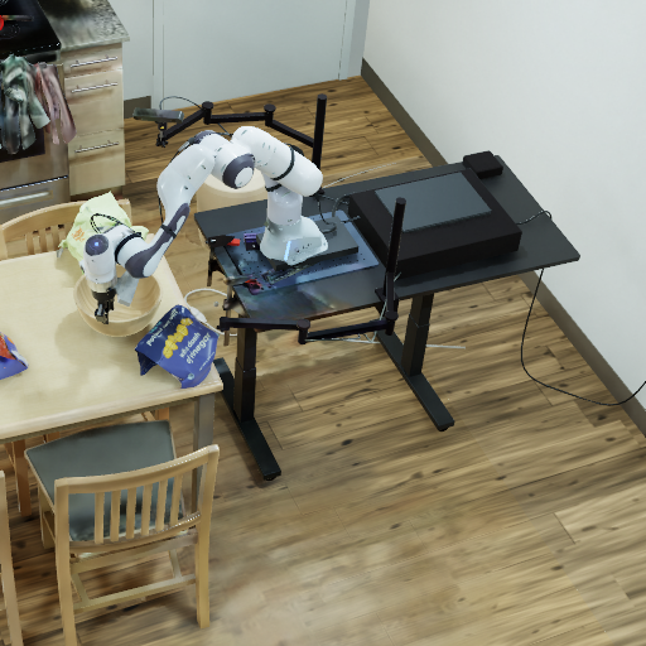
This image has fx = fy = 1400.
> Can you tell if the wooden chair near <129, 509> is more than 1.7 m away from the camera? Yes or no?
yes
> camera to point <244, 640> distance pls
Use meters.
About 4.54 m.
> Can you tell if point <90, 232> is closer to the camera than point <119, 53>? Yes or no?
yes
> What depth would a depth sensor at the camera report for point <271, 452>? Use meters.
About 5.02 m.
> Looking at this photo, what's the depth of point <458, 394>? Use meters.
Looks like 5.43 m.
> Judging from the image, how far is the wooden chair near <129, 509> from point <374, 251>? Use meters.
It's about 1.31 m.
